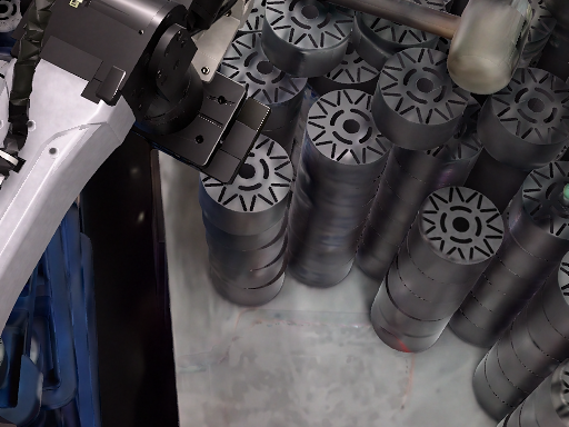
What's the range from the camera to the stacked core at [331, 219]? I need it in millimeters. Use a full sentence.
The distance between the camera and the stacked core at [331, 219] comes out to 947 millimeters.
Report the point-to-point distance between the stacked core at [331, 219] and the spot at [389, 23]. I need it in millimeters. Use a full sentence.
The spot at [389, 23] lies at a distance from the stacked core at [331, 219] of about 182 millimeters.
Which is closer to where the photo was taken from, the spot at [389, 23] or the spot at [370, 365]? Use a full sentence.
Of the spot at [389, 23] and the spot at [370, 365], nearest the camera position is the spot at [389, 23].
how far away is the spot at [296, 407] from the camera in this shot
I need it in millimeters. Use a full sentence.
The camera is separated from the spot at [296, 407] by 1019 millimeters.
